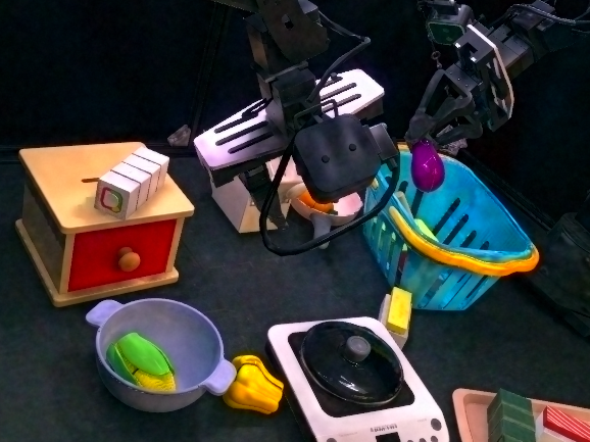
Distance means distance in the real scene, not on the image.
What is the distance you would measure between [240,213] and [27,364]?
34.8 cm

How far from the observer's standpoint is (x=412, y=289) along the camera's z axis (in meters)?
0.834

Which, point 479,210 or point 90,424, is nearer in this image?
point 90,424

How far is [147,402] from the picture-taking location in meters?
0.579

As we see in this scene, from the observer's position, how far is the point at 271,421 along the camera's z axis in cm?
64.9

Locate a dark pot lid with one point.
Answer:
(355, 366)

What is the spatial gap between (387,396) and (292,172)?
0.323 metres

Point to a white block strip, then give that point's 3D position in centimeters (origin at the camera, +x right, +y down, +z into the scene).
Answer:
[124,203], at (-17.4, -1.8, 64.8)

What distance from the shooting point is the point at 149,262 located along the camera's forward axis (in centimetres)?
73.9

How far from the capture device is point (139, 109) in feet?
3.116

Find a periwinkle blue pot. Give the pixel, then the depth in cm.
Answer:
(195, 343), 67.2 cm

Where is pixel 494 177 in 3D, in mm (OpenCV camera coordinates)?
(393, -87, 1263)

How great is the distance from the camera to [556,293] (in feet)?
3.082

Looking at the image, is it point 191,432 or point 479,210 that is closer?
point 191,432

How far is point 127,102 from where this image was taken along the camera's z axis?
93.2 centimetres

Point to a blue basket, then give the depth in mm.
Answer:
(419,259), 800 mm

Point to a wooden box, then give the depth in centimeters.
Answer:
(82, 254), 67.2 centimeters

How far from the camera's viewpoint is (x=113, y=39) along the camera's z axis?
2.829 feet

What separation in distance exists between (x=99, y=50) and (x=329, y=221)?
39.9 centimetres

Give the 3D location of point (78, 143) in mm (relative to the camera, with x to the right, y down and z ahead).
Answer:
(-321, -115, 939)

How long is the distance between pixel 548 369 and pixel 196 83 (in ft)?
2.104

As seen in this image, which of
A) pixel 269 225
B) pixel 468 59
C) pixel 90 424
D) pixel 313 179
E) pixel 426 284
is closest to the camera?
pixel 313 179
